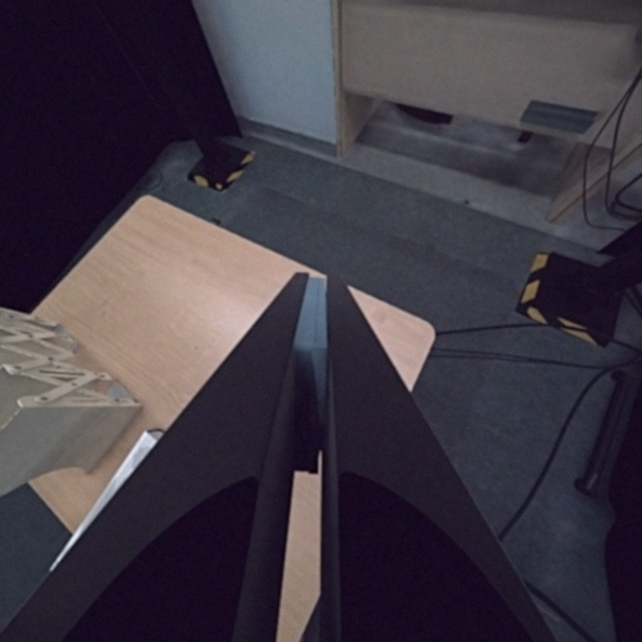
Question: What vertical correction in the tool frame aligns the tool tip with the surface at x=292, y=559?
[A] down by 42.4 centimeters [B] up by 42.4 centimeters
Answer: A

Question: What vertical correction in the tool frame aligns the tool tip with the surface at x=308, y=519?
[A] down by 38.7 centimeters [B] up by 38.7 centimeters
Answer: A

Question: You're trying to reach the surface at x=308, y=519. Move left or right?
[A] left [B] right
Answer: A

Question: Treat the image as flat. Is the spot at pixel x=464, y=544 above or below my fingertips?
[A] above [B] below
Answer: B

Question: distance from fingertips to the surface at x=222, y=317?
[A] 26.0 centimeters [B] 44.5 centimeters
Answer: B

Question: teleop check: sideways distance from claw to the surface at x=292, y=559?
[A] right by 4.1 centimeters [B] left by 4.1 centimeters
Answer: B

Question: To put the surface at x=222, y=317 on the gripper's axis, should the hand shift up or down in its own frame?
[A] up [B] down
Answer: B

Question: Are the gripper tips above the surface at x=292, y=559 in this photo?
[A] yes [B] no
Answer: A

